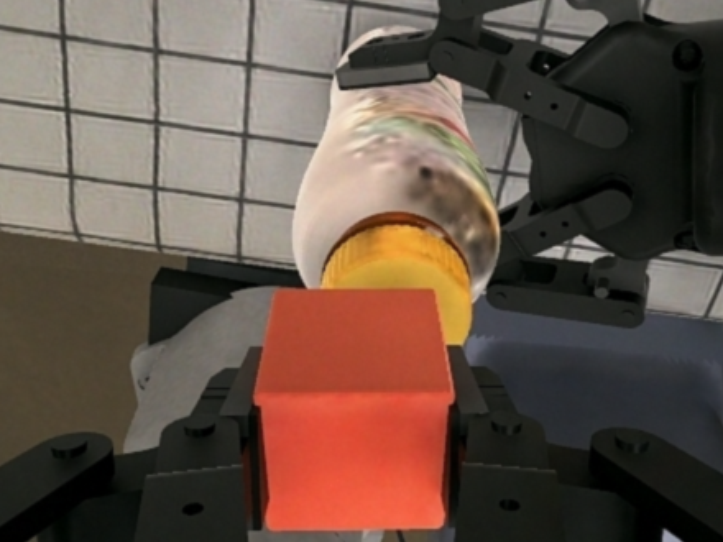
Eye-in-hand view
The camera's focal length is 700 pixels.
The range from the camera to point <347, 97> is 26 cm.
The orange cube near <342, 427> is at a depth of 13 cm.
The 3D distance between the orange cube near <342, 427> and point <347, 97> comes to 17 cm.
From where the picture was taken, point <684, 475> is about 10 cm away.
Taking point <396, 232> as the reference, point <497, 140> is farther away by 20 cm.
In this image, the depth of point <595, 289> is roughly 26 cm.
